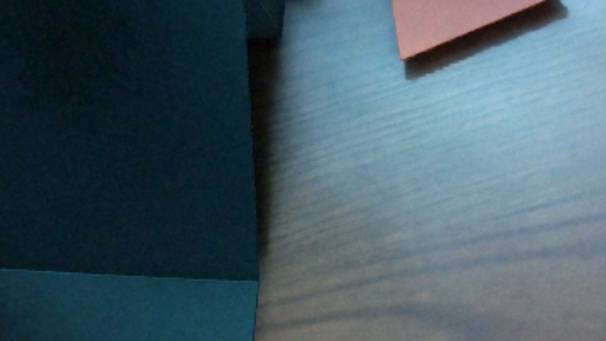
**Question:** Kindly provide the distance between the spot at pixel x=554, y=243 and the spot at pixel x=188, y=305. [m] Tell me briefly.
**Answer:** My estimate is 0.218 meters.

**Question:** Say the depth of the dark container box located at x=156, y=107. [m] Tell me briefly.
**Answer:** Somewhere near 0.482 meters.

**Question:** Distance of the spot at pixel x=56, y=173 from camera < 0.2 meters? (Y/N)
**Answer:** N

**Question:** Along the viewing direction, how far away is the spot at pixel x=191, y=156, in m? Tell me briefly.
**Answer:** I'd say 0.483 meters.

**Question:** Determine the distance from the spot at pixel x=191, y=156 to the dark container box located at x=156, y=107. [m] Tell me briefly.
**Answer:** My estimate is 0.035 meters.

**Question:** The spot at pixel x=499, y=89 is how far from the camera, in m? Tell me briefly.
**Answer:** Depth: 0.488 meters.

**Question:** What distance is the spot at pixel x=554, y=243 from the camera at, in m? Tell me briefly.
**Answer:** Estimated at 0.458 meters.

